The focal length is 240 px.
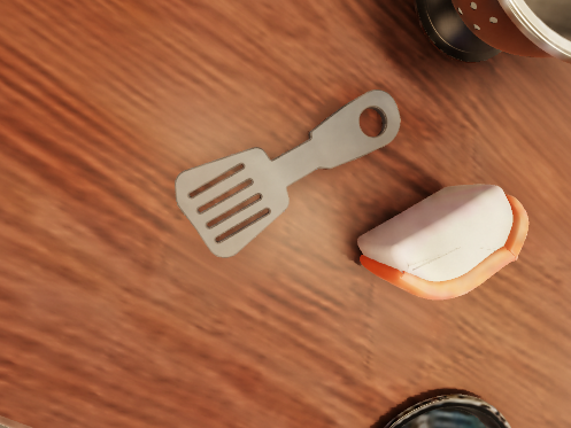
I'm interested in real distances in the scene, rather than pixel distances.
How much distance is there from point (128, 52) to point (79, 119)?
0.030 m

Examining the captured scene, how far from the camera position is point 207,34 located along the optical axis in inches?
3.25

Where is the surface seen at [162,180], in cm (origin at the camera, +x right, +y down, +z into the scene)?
(-4.9, -1.3, 8.5)

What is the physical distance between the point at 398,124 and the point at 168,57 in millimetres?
97

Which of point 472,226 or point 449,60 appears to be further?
point 449,60

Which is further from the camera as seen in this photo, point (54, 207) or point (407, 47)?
point (407, 47)

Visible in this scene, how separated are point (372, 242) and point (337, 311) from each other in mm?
39

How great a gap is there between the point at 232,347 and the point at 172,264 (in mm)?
45

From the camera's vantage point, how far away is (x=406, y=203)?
0.118 m

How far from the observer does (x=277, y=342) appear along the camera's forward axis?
0.109 meters

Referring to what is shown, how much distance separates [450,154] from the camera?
0.121 meters

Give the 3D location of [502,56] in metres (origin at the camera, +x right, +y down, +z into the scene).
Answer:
(0.099, -0.074, 0.121)

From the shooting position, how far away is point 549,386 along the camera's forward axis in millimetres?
161

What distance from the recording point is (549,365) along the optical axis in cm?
15.9

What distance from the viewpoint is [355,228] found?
112mm

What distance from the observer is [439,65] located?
11.3cm
